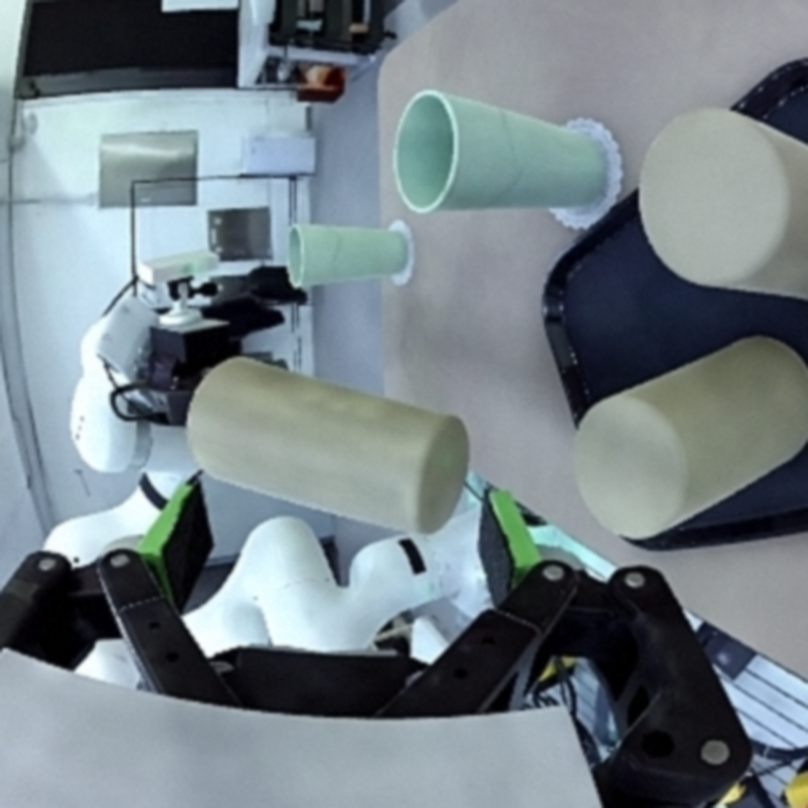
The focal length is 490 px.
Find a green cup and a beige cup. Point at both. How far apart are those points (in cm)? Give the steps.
Green cup: pixel (366, 253), depth ~ 66.9 cm
Beige cup: pixel (248, 441), depth ~ 27.0 cm
Offset across the image ~ 18.5 cm
Depth offset = 66.9 - 27.0 = 39.9 cm
Straight-line distance = sqrt(offset across the image**2 + depth offset**2) = sqrt(18.5**2 + 39.9**2) = 44.0 cm
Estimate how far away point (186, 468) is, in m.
0.549
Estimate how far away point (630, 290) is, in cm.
35.5
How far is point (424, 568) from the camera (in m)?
0.630
